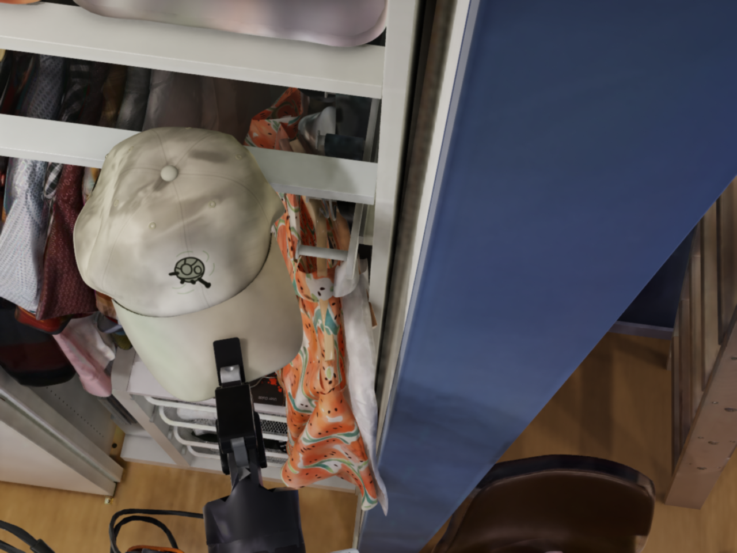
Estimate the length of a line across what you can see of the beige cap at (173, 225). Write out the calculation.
Real size: about 24.6 cm
Endpoints: (120, 141), (267, 374)
Size in the image = sqrt((267 - 120)^2 + (374 - 141)^2) = 275 px
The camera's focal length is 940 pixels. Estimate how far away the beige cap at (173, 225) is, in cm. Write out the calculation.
Depth = focal length * real size / size in the image = 940 * 24.6 / 275 = 84.1 cm
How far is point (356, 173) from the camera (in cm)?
89.3
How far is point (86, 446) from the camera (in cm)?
224.2
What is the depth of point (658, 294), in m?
2.529
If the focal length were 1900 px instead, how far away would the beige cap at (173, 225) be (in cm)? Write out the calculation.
Depth = focal length * real size / size in the image = 1900 * 24.6 / 275 = 170.0 cm
